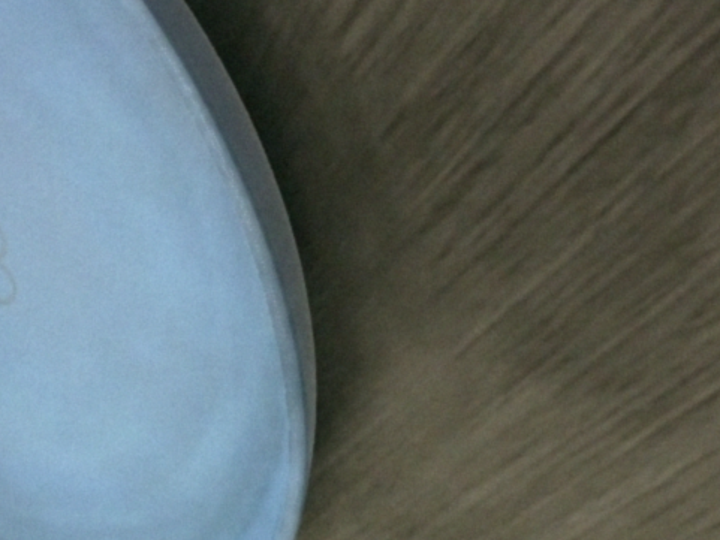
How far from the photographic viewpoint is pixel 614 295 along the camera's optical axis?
162mm

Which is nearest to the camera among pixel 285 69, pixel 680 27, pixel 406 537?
pixel 680 27

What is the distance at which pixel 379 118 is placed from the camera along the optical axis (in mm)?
167

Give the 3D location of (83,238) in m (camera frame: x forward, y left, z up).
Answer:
(0.203, 0.052, 0.006)

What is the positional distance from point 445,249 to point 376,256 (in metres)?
0.013

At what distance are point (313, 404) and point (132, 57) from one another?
0.207 feet

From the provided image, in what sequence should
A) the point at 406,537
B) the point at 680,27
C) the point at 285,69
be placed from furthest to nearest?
1. the point at 406,537
2. the point at 285,69
3. the point at 680,27

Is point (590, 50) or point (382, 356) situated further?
point (382, 356)

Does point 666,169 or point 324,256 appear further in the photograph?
point 324,256

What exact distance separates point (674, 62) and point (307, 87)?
5.7cm

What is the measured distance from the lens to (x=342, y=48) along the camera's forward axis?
0.164m

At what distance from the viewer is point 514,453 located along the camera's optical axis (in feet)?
0.607

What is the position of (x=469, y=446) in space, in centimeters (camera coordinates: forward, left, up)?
(18.9, -1.9, -3.1)

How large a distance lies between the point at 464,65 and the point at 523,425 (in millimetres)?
63

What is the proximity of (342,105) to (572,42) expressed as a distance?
39mm

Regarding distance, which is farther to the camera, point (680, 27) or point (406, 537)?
point (406, 537)

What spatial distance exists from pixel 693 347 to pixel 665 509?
3.2 centimetres

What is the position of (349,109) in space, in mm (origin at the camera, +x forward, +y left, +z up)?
(169, 2, 25)

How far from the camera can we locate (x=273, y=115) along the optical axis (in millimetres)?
176

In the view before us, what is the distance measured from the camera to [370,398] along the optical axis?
19.4 centimetres

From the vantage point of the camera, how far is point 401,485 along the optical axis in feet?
0.659

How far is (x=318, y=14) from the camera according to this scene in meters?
0.164

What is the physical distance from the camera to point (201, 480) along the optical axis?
0.712 ft
